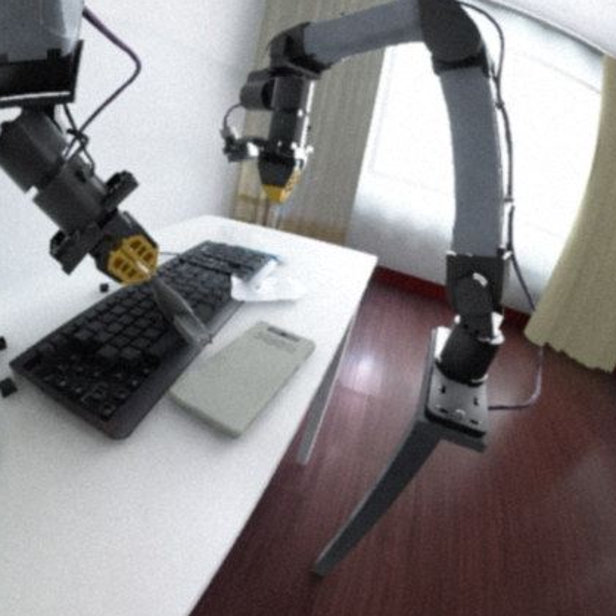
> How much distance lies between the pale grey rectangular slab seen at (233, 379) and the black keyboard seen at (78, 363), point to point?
150 mm
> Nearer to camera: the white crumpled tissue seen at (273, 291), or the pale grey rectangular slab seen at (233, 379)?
The pale grey rectangular slab
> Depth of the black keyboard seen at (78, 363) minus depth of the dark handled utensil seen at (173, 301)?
-76 mm
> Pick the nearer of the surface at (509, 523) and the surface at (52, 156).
The surface at (52, 156)
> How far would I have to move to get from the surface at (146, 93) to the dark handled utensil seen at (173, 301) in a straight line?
1490 mm
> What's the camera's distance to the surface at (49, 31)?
94 mm
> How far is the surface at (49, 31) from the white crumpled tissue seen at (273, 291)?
386 mm
